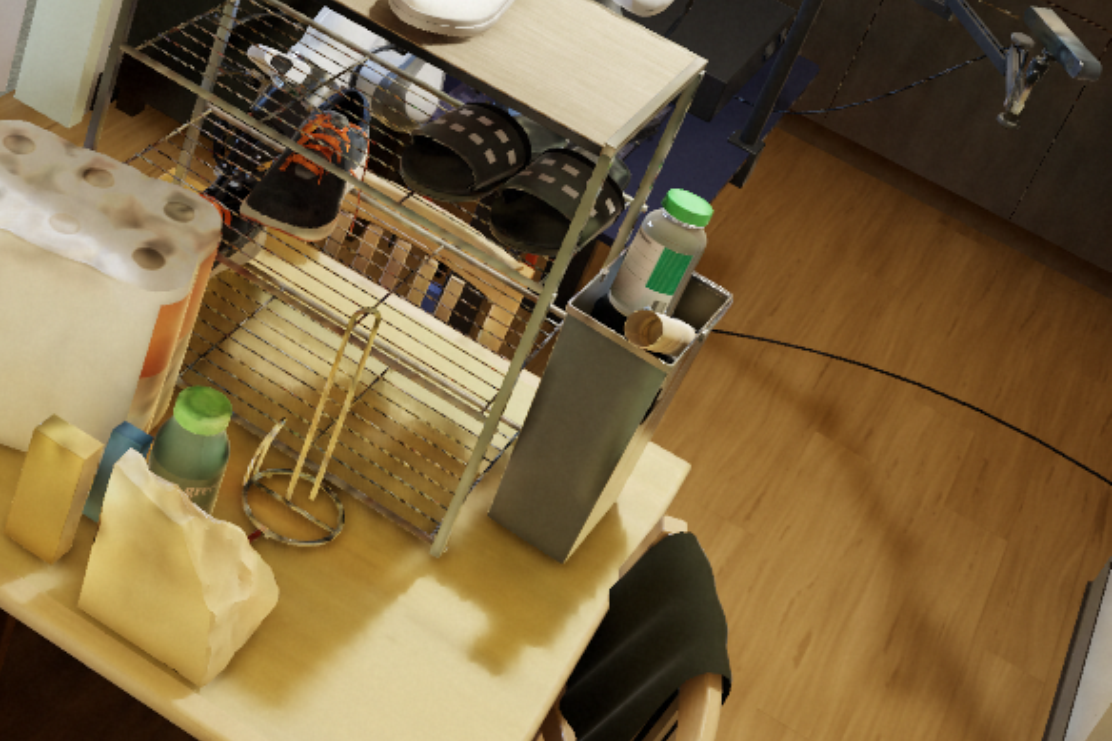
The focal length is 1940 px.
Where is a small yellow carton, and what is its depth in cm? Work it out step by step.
Location: (33, 519)
Endpoints: (19, 478), (85, 500)
Span in the image = √((85 − 19)² + (500 − 478)²) = 70 px
Real span ≈ 7.8 cm
Depth = focal length × real span / span in the image = 1940 × 7.8 / 70 = 216.2 cm
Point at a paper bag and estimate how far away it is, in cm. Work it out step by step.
Location: (178, 618)
Endpoints: (98, 522), (250, 636)
Span in the image = √((250 − 98)² + (636 − 522)²) = 190 px
Real span ≈ 21.7 cm
Depth = focal length × real span / span in the image = 1940 × 21.7 / 190 = 221.6 cm
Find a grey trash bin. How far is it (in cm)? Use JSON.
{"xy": [585, 463], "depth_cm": 236.9}
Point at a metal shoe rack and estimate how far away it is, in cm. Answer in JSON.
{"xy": [558, 75], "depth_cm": 218.5}
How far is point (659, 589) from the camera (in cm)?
235.3
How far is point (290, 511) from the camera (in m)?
2.380
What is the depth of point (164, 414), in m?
2.462
